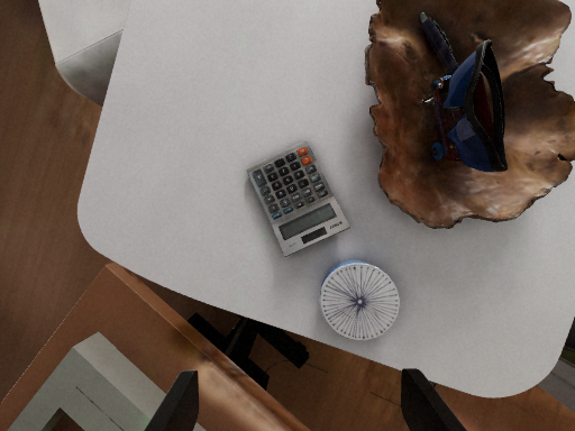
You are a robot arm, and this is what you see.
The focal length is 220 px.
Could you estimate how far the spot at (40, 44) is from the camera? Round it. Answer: 115 cm
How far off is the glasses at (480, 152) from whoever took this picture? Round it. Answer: 23 cm
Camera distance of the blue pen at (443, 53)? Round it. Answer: 28 cm
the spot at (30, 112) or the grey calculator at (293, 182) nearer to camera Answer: The grey calculator at (293, 182)
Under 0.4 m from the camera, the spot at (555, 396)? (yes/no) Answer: No
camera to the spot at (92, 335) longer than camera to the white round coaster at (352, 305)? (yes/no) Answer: Yes
